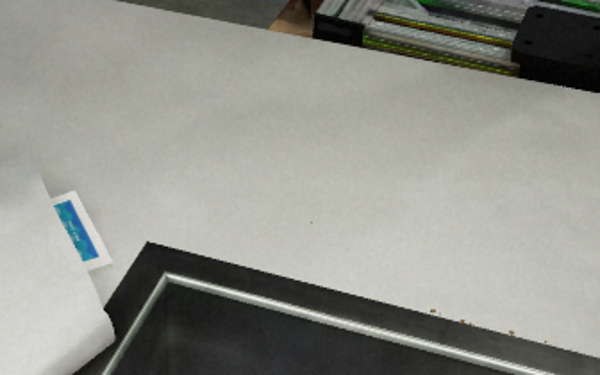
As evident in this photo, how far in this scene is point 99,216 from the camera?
0.489 m

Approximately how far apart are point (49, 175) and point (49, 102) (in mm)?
65

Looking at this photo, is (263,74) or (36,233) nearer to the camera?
(36,233)

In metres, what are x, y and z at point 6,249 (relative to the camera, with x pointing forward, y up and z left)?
(0.448, -0.027, 0.128)

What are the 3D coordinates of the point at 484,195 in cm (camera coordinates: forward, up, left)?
(51.6, -0.4, -9.1)

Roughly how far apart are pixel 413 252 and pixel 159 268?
116mm

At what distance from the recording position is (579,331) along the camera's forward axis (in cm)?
44.8

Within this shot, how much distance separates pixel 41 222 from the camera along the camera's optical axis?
1.502 ft

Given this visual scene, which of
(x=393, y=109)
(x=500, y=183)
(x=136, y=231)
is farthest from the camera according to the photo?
(x=393, y=109)

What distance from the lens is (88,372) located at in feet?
1.357

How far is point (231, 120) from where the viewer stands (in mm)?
555

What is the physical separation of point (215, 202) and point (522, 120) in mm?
179

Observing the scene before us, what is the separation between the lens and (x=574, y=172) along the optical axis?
0.535 meters

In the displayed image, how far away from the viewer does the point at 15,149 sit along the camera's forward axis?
527 mm

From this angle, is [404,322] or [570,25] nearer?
[404,322]

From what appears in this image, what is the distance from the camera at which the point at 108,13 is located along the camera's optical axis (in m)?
0.638

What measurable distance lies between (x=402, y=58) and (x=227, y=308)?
8.76 inches

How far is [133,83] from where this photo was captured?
579mm

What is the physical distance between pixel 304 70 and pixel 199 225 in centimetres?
14.7

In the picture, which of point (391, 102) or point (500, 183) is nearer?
point (500, 183)

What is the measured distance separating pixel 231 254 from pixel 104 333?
0.080m

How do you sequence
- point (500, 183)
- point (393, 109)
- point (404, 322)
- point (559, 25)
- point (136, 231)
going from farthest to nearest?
point (559, 25), point (393, 109), point (500, 183), point (136, 231), point (404, 322)

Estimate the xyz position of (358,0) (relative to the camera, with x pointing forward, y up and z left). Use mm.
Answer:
(807, 145, -45)
